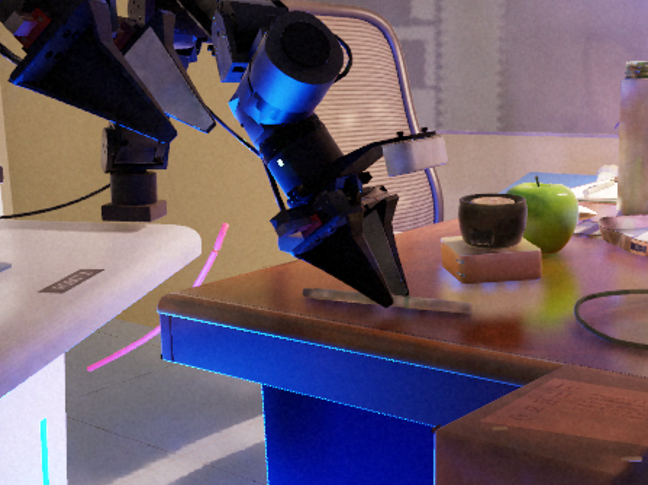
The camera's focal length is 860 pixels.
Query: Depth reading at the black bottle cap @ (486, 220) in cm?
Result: Looking through the camera, the black bottle cap @ (486, 220) is about 75.2 centimetres away.
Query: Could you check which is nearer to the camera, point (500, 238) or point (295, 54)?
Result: Out of point (500, 238) and point (295, 54), closest to the camera is point (295, 54).
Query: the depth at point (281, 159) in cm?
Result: From where the picture was taken, point (281, 159) is about 67.7 centimetres away.
